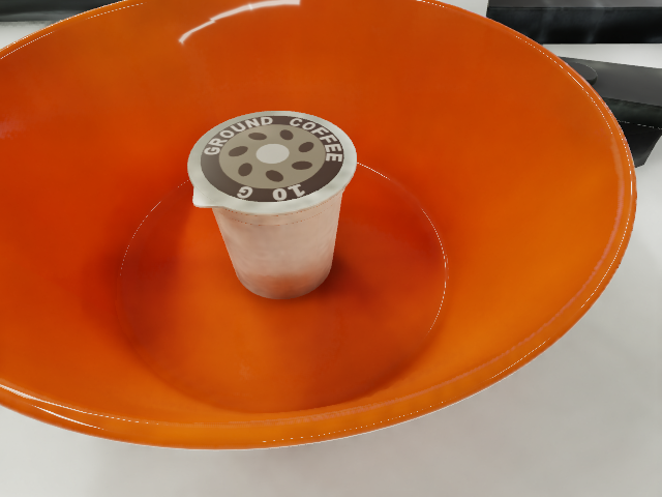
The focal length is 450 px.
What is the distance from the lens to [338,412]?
2.45 inches

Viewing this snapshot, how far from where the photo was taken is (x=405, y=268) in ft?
0.528

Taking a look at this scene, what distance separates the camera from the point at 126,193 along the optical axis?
0.167m

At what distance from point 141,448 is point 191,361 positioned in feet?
0.086

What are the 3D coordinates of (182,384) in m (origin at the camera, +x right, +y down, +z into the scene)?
(-0.043, 0.039, 0.129)

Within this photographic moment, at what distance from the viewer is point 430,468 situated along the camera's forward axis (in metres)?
0.119

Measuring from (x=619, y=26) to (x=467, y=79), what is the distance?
20.4 centimetres

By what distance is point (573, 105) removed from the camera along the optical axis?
124 millimetres

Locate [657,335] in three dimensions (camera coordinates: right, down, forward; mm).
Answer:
(107, 29, 147)

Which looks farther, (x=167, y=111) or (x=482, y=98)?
(x=167, y=111)

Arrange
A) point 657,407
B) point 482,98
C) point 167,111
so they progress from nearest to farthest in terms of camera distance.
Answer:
point 657,407 < point 482,98 < point 167,111

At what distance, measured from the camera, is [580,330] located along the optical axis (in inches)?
5.84

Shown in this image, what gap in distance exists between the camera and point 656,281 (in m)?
0.163

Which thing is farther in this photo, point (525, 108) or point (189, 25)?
point (189, 25)

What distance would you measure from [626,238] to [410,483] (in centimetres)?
7.9

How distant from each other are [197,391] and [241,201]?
57mm

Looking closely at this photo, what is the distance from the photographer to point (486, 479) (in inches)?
4.63
